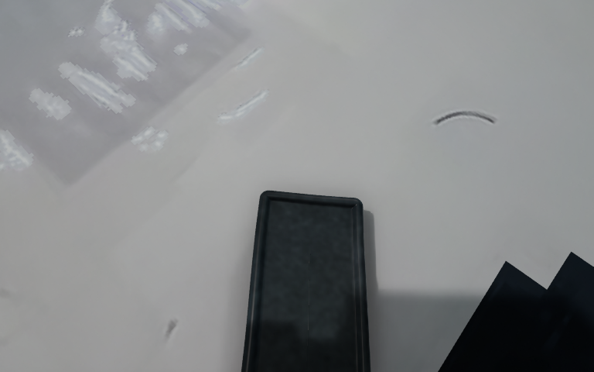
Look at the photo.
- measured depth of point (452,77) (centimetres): 23.2
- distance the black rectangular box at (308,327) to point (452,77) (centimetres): 17.7
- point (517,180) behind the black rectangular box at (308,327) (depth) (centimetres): 5.4
